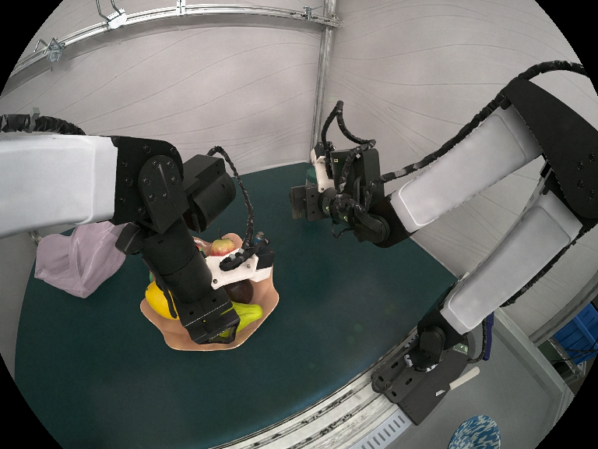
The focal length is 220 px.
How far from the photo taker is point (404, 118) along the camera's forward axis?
0.530 metres

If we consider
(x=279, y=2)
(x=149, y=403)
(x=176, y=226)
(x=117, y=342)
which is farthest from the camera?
(x=279, y=2)

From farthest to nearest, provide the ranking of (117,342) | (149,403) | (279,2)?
(279,2), (117,342), (149,403)

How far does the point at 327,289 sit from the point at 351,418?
0.256m

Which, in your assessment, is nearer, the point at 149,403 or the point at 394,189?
the point at 149,403

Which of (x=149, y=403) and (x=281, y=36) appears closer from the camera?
(x=149, y=403)

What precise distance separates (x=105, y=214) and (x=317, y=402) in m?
0.367

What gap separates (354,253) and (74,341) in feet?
2.243

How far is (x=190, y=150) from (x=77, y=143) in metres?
0.658

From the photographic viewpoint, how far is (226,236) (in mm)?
447

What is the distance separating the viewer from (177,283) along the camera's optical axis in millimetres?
201

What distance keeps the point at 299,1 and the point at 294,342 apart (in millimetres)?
953

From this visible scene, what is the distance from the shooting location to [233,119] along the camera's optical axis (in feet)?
2.208

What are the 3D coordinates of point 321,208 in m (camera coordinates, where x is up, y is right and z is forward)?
(0.029, 0.041, 0.409)

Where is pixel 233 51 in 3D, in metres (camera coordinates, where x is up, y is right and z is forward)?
(0.528, -0.198, 0.520)

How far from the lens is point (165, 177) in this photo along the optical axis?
0.453 ft

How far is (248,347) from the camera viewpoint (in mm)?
334

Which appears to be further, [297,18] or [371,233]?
[297,18]

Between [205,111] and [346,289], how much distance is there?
64.9cm

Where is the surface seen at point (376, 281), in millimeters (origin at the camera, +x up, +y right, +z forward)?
(-124, 170, 461)

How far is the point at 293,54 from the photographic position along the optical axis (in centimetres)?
61.7

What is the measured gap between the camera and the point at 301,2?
49.0cm

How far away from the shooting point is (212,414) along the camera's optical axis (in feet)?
0.770
